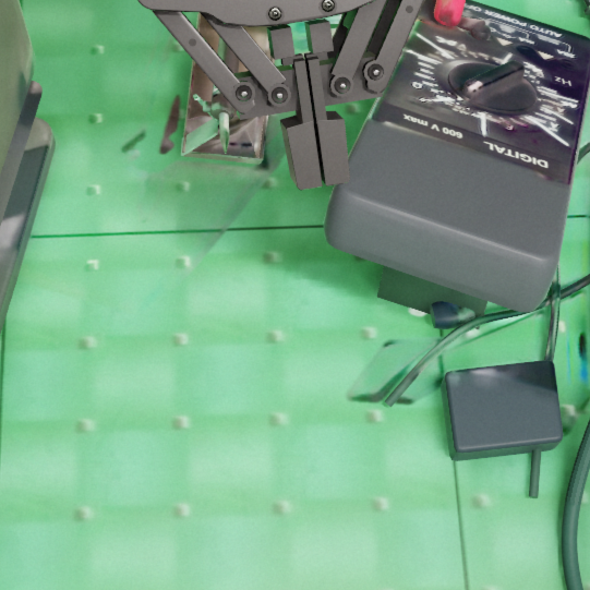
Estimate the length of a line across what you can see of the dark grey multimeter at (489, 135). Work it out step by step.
True span ~ 14.2 cm
Opposite edges: (408, 307), (544, 22)
Span in the image = sqrt((544 - 408)**2 + (307 - 22)**2) = 316 px
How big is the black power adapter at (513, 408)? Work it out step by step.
True span ~ 4.7 cm
Opposite edges: (444, 417), (559, 403)
Span in the image = sqrt((559 - 444)**2 + (417 - 403)**2) = 116 px
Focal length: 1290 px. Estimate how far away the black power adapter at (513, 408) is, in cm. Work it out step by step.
Distance = focal length * true span / span in the image = 1290 * 4.7 / 116 = 52.3 cm
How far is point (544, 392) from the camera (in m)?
0.524
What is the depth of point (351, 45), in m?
0.366
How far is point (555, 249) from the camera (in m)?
0.439
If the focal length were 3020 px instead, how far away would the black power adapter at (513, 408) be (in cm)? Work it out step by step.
Distance = focal length * true span / span in the image = 3020 * 4.7 / 116 = 122.4 cm
